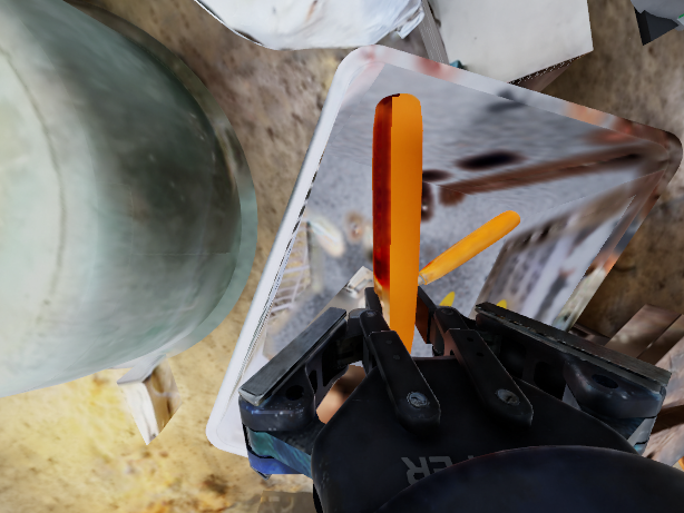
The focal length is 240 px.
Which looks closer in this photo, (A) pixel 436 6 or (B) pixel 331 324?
(B) pixel 331 324

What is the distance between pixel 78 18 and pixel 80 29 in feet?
0.085

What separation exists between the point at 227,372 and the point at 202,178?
0.819ft

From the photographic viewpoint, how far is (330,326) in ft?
0.348

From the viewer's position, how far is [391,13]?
29.7cm

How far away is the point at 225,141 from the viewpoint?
1.267 ft

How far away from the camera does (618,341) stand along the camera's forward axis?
0.287 meters

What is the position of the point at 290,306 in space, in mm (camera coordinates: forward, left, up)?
(374, 80, -78)

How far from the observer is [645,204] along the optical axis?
0.609ft

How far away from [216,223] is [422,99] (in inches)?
12.10

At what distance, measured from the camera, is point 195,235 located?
12.66 inches

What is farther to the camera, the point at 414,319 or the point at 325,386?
the point at 414,319

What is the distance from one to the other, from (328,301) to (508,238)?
0.937 ft

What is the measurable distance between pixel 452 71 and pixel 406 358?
188mm

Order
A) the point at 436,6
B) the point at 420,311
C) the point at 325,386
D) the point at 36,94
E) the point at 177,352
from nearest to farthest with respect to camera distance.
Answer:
the point at 325,386
the point at 420,311
the point at 36,94
the point at 436,6
the point at 177,352

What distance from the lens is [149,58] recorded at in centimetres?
33.5

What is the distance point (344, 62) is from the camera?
16.2 cm

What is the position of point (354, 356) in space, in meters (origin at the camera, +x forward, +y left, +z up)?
(0.118, -0.006, -0.049)

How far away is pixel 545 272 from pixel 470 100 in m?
0.199

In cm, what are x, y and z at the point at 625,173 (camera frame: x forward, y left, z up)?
(20.5, -24.6, 7.2)

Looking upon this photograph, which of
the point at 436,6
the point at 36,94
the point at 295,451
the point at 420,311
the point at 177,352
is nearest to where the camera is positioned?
the point at 295,451

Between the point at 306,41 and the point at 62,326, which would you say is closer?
the point at 62,326

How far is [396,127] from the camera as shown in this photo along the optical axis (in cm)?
12.4
